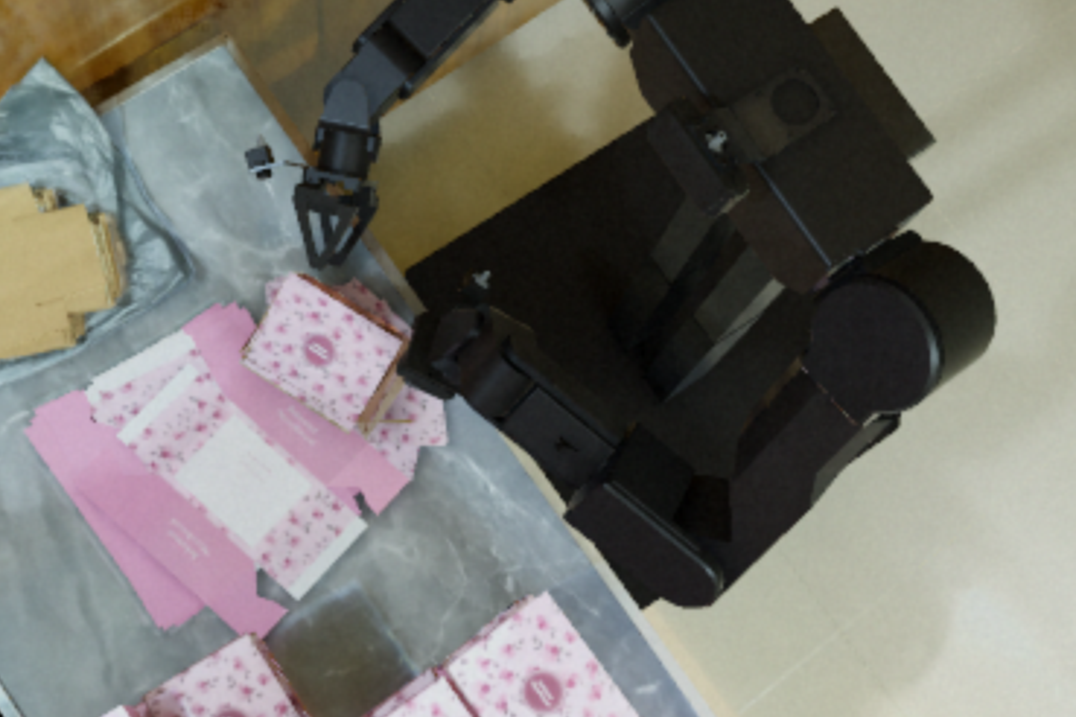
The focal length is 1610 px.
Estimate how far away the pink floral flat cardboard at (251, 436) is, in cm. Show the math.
True size ≈ 27.0 cm
Edge pixels: (181, 370), (358, 536)
Apparent size = √((358 - 181)² + (536 - 370)²) = 243 px
Depth = focal length · true size / apparent size = 1610 · 27.0 / 243 = 178.9 cm
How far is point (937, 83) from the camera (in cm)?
282.0
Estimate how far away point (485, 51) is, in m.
2.72
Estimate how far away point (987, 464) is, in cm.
268.8
